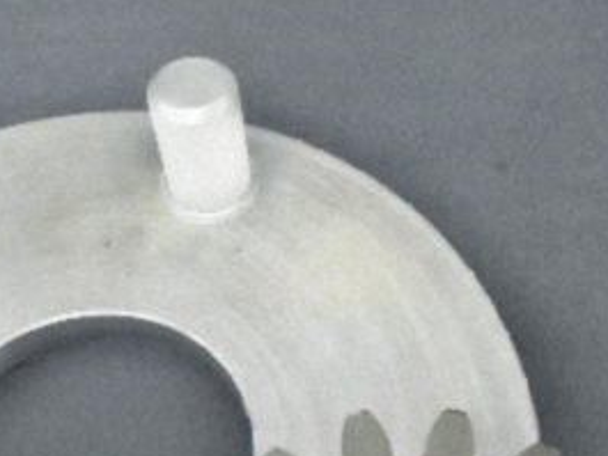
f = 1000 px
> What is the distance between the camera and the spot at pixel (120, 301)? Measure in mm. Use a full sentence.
The spot at pixel (120, 301) sits 166 mm from the camera.
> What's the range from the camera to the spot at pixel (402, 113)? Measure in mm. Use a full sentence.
The scene depth at the spot at pixel (402, 113) is 198 mm.
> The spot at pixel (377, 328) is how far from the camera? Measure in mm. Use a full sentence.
From the viewpoint of this photo, the spot at pixel (377, 328) is 161 mm away.
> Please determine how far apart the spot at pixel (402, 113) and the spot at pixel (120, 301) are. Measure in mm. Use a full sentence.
A straight line from the spot at pixel (402, 113) to the spot at pixel (120, 301) would be 68 mm long.
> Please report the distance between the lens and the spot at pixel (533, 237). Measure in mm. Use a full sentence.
The spot at pixel (533, 237) is at a depth of 180 mm.
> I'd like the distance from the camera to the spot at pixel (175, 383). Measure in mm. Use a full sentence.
From where the picture was taken, the spot at pixel (175, 383) is about 166 mm away.
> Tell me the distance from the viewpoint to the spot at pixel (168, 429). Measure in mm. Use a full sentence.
The spot at pixel (168, 429) appears at a camera distance of 162 mm.
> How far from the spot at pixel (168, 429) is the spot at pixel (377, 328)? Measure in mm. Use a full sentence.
The actual distance between the spot at pixel (377, 328) and the spot at pixel (168, 429) is close to 37 mm.
